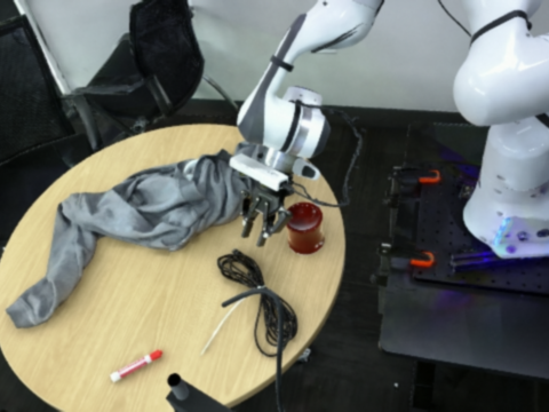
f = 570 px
Q: Need the farther of the chair seen at <143, 66> and the grey sweatshirt seen at <175, 199> from the camera. Return JSON.
A: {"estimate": "chair"}
Q: Under 7 feet from the camera, the point at <197, 359>? Return JSON.
A: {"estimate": true}
Q: Please report the distance between the lens and the point at <129, 322>. Give it in feet. No need to be exact. Return JSON.
A: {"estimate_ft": 4}
